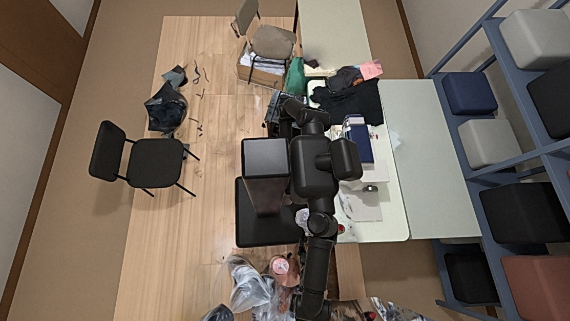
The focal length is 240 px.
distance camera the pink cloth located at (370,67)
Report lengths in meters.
Maybe 1.83 m.
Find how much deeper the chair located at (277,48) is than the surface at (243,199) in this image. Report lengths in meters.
It's 0.33 m farther away.
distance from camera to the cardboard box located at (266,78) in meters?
I'd say 2.46 m.
